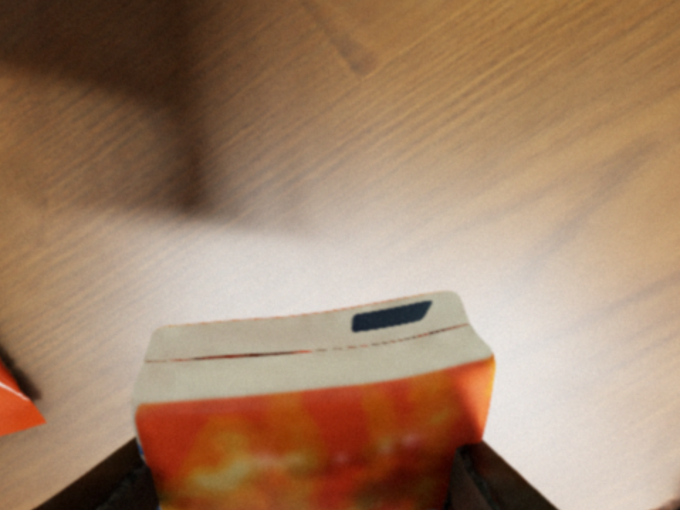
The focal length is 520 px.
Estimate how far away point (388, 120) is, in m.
0.18
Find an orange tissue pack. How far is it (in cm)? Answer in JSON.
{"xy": [244, 424], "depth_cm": 7.0}
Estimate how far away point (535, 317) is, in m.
0.22
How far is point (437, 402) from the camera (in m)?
0.08
